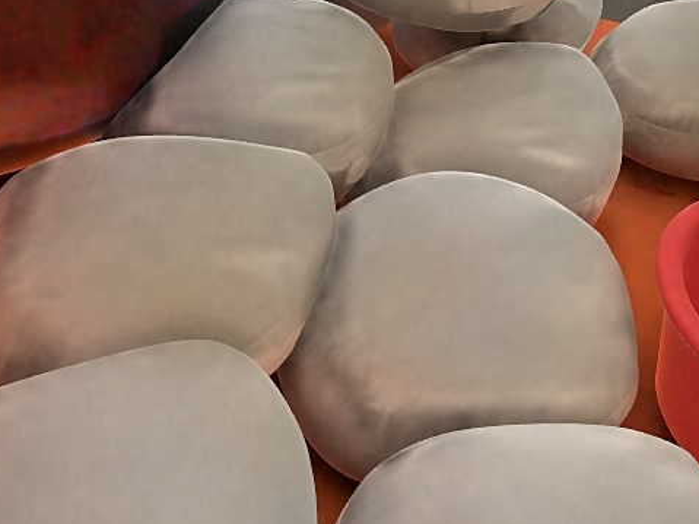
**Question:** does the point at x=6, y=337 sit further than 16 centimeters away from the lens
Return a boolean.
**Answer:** true

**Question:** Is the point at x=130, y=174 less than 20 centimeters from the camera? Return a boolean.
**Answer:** false

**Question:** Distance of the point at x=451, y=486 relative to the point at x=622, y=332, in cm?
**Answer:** 6.9 centimeters

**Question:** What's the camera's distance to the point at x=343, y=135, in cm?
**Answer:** 27.6 centimeters

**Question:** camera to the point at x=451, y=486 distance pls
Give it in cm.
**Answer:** 18.8 centimeters

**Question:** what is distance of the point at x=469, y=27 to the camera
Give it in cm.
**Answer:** 31.2 centimeters

